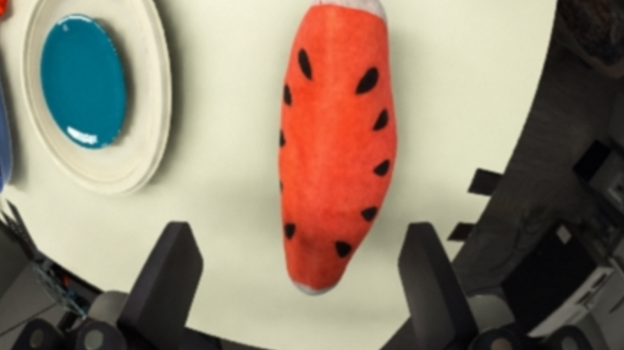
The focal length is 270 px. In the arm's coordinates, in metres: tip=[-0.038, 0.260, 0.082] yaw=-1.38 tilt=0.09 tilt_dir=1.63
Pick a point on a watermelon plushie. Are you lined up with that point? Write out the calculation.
Watermelon plushie: pixel (352, 163)
Spot straight below the gripper: (308, 188)
Offset right in the image ≈ 0.017 m
Offset up in the image ≈ 0.011 m
Image right, in the arm's axes = (cos(yaw), sin(yaw)) = (cos(-1.38), sin(-1.38)) = (0.190, -0.982)
Image up, in the arm's axes = (-sin(yaw), cos(yaw)) = (0.982, 0.190)
Move = offset right · image right + offset up · image up = 0.017 · (0.190, -0.982) + 0.011 · (0.982, 0.190) = (0.014, -0.015) m
New position = tip + move = (-0.038, 0.260) + (0.014, -0.015) = (-0.024, 0.245) m
Length of the move = √(0.014² + (-0.015)²) = 0.021 m
Lined up (within 0.02 m)? 0.021 ≥ 0.02, so no
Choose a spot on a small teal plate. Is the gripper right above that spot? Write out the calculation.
Small teal plate: pixel (87, 49)
Spot straight below the gripper: (308, 188)
Offset right in the image ≈ -0.148 m
Offset up in the image ≈ 0.070 m
Image right, in the arm's axes = (cos(yaw), sin(yaw)) = (cos(-1.38), sin(-1.38)) = (0.190, -0.982)
Image up, in the arm's axes = (-sin(yaw), cos(yaw)) = (0.982, 0.190)
Move = offset right · image right + offset up · image up = -0.148 · (0.190, -0.982) + 0.070 · (0.982, 0.190) = (0.041, 0.159) m
New position = tip + move = (-0.038, 0.260) + (0.041, 0.159) = (0.003, 0.419) m
Length of the move = √(0.041² + 0.159²) = 0.164 m
Lined up (within 0.02 m)? 0.164 ≥ 0.02, so no
